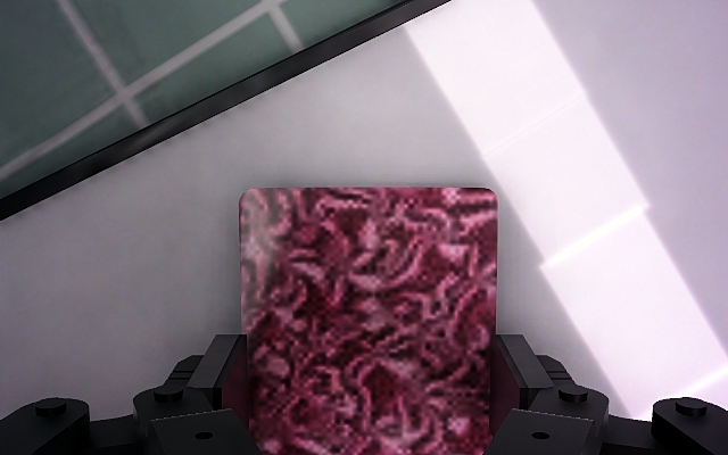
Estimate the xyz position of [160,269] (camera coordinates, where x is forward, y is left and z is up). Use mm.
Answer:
(193, 46, -9)

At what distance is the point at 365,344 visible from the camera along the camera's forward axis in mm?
192

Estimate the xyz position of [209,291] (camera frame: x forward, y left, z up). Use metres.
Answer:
(0.194, 0.035, -0.014)

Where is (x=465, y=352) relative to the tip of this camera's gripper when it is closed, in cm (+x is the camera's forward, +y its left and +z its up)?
(0.0, -2.1, 0.7)

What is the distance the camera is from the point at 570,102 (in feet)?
0.614

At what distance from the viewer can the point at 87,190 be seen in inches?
7.50

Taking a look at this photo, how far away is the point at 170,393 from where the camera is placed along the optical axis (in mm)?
146

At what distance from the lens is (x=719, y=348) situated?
0.197m

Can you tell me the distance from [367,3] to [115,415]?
11.0 cm

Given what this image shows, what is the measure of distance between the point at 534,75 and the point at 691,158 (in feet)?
0.129

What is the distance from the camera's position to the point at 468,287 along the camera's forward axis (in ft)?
0.620

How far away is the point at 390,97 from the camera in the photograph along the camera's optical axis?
187mm

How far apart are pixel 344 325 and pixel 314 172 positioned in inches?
1.36

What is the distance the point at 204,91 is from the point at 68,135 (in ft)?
0.105

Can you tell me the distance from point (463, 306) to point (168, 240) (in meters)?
0.067

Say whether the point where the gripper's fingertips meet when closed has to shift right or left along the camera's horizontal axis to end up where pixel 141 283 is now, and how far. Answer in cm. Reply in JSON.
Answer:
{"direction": "left", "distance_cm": 5.1}

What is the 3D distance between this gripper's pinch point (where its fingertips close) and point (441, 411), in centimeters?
1.8

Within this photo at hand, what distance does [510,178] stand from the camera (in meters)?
0.190

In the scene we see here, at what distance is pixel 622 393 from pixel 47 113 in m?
0.145

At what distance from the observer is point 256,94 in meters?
0.186

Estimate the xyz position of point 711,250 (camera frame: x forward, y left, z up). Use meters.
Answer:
(0.193, -0.078, -0.005)
